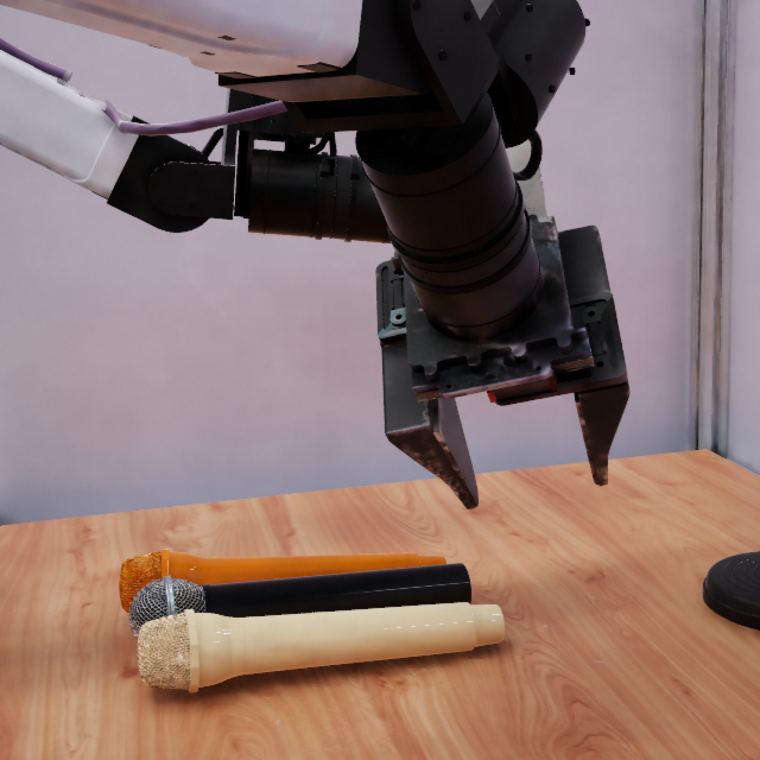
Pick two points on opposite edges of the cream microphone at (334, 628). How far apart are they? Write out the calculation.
Actual span ≈ 23.4 cm
Endpoints: (137, 659), (495, 604)
Apparent span = √((495 − 137)² + (659 − 604)²) = 362 px
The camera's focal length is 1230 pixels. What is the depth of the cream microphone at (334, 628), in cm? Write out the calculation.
Depth = focal length × actual span ÷ apparent span = 1230 × 23.4 ÷ 362 = 79.5 cm
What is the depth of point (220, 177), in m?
0.79
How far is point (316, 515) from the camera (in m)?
1.09
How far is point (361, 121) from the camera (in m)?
0.47
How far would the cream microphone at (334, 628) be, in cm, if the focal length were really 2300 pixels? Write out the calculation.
Depth = focal length × actual span ÷ apparent span = 2300 × 23.4 ÷ 362 = 148.7 cm
